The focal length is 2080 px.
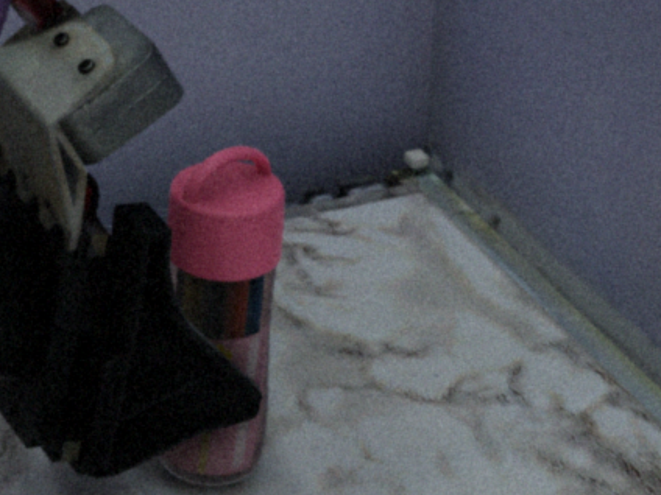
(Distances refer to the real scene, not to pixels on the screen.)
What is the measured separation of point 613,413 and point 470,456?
0.232 ft

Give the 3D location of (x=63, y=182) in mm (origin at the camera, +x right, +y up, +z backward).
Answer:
(-87, 21, -672)

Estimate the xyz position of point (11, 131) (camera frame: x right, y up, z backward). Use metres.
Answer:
(-0.108, 0.039, -0.698)

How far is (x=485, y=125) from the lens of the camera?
1030 millimetres

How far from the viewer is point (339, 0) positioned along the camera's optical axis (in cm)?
102.7

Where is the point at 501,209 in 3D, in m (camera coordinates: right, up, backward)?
(0.084, 0.019, -1.030)

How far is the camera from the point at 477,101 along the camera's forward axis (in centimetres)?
103.3

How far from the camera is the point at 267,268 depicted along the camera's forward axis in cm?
75.8

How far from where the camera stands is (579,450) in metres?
0.85

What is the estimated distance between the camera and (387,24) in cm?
104.7

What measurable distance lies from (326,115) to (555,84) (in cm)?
14.0

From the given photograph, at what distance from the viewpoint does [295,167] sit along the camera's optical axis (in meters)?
1.06

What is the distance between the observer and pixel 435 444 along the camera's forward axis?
845 millimetres

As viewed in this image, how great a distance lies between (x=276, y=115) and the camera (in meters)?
1.04
